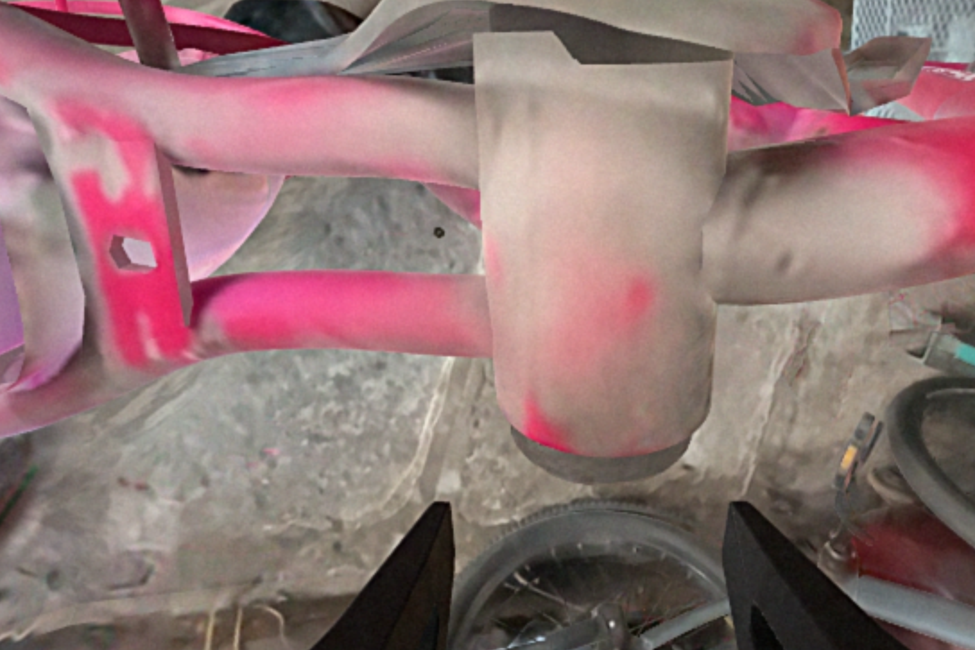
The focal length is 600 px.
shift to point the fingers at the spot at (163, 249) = Left 6.9 centimeters / up 4.6 centimeters.
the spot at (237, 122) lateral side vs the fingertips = Left.
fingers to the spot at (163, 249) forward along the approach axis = 1.4 centimeters.
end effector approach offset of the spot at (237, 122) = 1.5 centimeters.
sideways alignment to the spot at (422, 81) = Left 2.7 centimeters.
